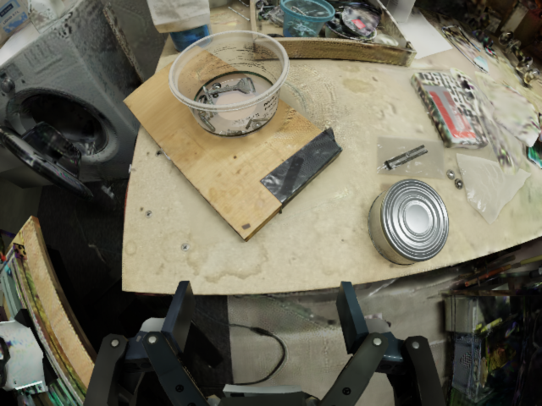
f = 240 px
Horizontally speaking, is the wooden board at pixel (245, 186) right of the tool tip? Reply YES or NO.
NO
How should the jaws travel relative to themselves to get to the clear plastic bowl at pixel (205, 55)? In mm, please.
69 mm left / 150 mm up / 168 mm forward
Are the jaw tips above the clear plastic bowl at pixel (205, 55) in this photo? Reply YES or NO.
NO
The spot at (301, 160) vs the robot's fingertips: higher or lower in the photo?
higher
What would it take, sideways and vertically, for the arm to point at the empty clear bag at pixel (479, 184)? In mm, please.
286 mm right / 20 mm up
